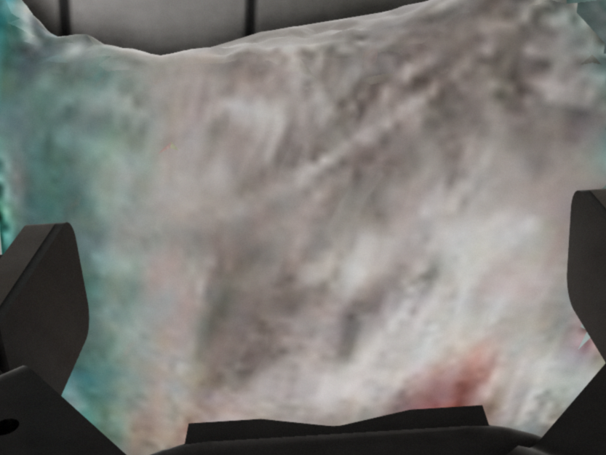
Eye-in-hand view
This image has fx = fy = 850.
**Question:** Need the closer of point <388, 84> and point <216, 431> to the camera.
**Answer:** point <216, 431>

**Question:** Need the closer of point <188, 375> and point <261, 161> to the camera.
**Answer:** point <261, 161>

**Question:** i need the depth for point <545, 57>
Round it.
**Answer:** 0.18 meters

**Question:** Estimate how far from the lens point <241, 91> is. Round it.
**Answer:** 0.18 meters

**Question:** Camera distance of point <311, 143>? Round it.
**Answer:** 0.18 meters

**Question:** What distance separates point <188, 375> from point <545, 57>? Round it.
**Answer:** 0.11 meters

